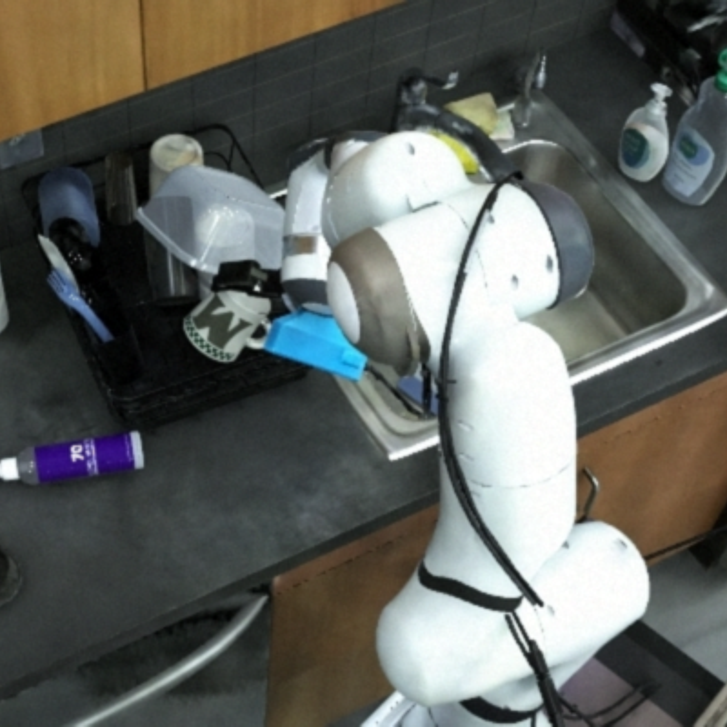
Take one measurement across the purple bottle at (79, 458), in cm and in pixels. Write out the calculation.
True size ≈ 15.6 cm
Edges: (16, 468), (141, 449)
Size in pixels = √((141 − 16)² + (468 − 449)²) = 126 px
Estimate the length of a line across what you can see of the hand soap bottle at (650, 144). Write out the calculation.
True size ≈ 7.0 cm
Edges: (620, 144), (668, 144)
Size in pixels = 668 − 620 = 48 px
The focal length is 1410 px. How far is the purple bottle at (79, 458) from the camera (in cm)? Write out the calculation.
Depth = focal length × true size ÷ size in pixels = 1410 × 15.6 ÷ 126 = 174.6 cm
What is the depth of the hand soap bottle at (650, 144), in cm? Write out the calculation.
Depth = focal length × true size ÷ size in pixels = 1410 × 7.0 ÷ 48 = 205.6 cm
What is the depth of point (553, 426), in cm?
108.0
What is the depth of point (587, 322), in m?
2.086
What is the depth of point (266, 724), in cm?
221.6
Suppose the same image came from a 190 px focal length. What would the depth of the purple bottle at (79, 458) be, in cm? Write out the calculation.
Depth = focal length × true size ÷ size in pixels = 190 × 15.6 ÷ 126 = 23.5 cm
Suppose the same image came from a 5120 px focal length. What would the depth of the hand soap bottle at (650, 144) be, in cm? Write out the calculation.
Depth = focal length × true size ÷ size in pixels = 5120 × 7.0 ÷ 48 = 746.7 cm
